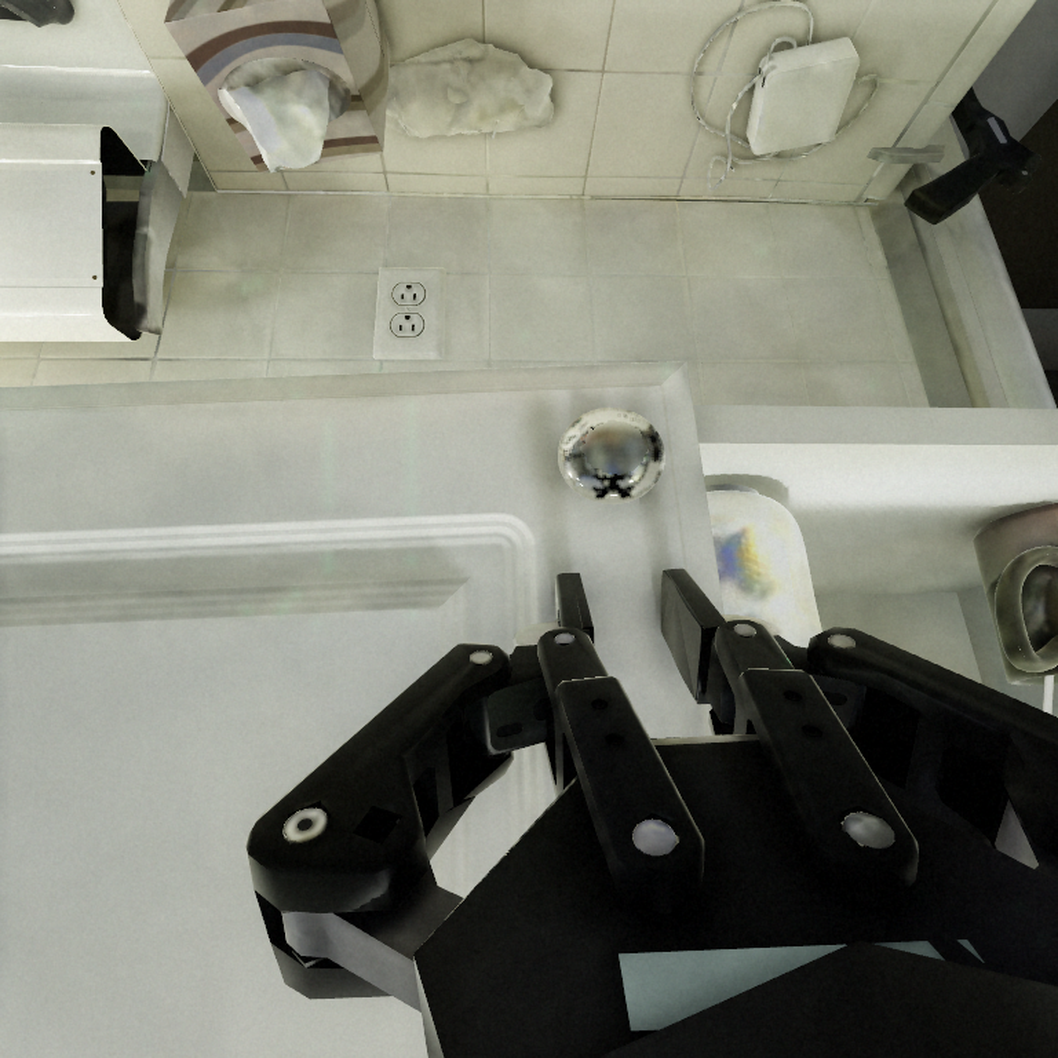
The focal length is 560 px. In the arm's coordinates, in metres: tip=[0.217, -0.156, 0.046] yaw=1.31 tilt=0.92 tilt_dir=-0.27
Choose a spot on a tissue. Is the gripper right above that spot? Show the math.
Tissue: pixel (272, 117)
Where the gripper would land: (609, 483)
Gap right in the image ≈ -0.198 m
Gap up in the image ≈ -0.112 m, after correcting for the viewing angle (in raw pixels, the point is above the landing spot)
Image right, in the arm's axes = (cos(yaw), sin(yaw)) = (cos(1.31), sin(1.31)) = (0.258, 0.966)
Image up, in the arm's axes = (-sin(yaw), cos(yaw)) = (-0.966, 0.258)
Move = gap right · image right + gap up · image up = -0.198 · (0.258, 0.966) + (-0.112) · (-0.966, 0.258) = (0.057, -0.220) m
Goal = tip + move = (0.217, -0.156) + (0.057, -0.220) = (0.274, -0.376) m
Distance to move = √(0.057² + (-0.220)²) = 0.227 m
Lined up (within 0.02 m)? 0.227 ≥ 0.02, so no
